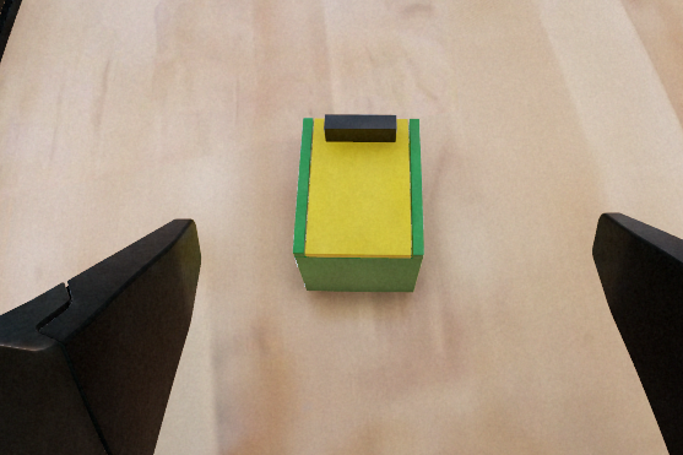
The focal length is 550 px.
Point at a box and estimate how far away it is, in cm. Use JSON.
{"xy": [372, 184], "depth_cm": 15.0}
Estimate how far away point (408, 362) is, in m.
0.162
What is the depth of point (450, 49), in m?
0.219
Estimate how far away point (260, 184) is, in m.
0.192
